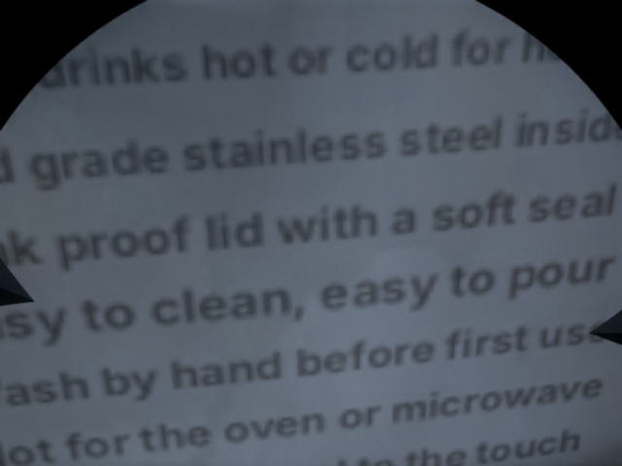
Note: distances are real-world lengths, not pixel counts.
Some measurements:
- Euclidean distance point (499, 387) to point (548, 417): 9 millimeters
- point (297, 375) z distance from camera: 79 millimeters
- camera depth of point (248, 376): 78 millimeters
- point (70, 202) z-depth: 67 millimeters
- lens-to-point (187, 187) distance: 68 millimeters
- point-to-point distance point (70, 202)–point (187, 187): 11 millimeters
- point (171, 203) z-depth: 69 millimeters
